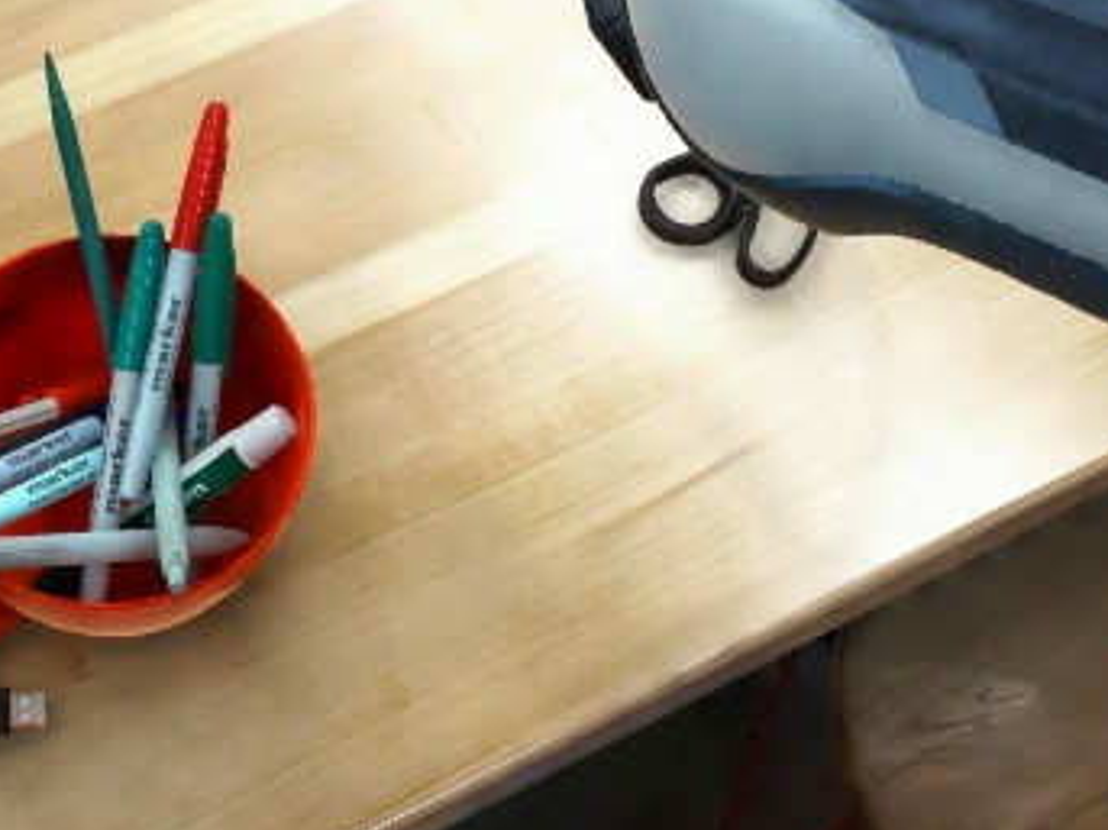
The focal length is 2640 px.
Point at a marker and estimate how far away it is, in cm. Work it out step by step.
Location: (169, 308)
Endpoints: (130, 500), (185, 252)
Size in the image = √((185 - 130)² + (500 - 252)²) = 254 px
True size ≈ 8.8 cm
Distance = focal length × true size / size in the image = 2640 × 8.8 / 254 = 91.5 cm
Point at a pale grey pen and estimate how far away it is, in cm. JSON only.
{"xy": [108, 544], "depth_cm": 89.8}
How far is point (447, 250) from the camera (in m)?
1.030
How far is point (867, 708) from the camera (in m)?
1.304
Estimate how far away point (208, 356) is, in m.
0.922
